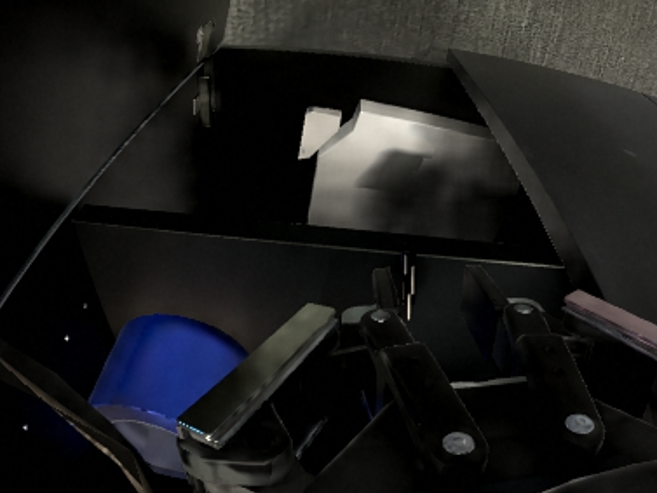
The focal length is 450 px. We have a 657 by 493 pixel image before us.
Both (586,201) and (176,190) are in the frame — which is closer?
(586,201)

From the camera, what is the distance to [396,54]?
2.042 ft

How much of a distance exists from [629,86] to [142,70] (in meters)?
0.743

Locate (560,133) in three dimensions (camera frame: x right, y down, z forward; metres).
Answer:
(0.198, -0.094, 0.337)

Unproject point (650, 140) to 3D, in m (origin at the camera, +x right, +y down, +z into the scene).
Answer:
(0.331, -0.105, 0.366)

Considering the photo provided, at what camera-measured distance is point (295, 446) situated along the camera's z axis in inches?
4.41

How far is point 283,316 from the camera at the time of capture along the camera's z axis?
281 millimetres

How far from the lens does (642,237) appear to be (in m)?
0.229

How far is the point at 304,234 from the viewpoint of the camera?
24.9 cm

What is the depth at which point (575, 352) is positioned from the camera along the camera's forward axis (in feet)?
0.395

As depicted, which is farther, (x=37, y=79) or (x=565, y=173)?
(x=565, y=173)

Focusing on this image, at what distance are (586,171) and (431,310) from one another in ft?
0.514

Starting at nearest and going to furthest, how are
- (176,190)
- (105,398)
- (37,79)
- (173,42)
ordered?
(37,79)
(105,398)
(173,42)
(176,190)

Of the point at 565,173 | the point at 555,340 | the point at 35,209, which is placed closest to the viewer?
the point at 555,340

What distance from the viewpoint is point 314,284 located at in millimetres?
262

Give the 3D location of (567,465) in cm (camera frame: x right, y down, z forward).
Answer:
(4.6, 4.3, 7.1)

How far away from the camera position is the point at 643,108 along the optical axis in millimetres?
454

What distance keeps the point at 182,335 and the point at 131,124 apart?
0.519 ft

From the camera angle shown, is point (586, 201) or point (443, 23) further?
point (443, 23)

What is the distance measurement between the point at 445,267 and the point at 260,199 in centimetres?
45.4

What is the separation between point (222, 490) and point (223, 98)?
550 mm

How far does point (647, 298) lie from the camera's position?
0.616 ft

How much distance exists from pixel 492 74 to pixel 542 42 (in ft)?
0.786
